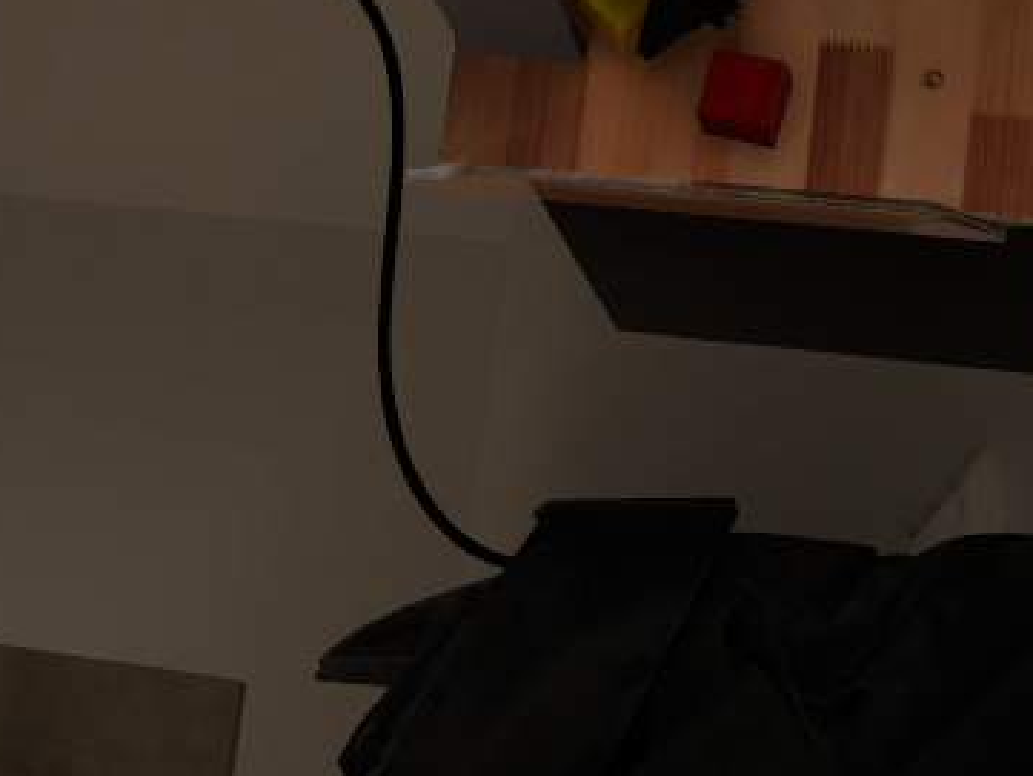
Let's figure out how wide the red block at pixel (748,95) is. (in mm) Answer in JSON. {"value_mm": 34}
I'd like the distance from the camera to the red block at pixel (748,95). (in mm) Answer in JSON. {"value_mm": 1145}
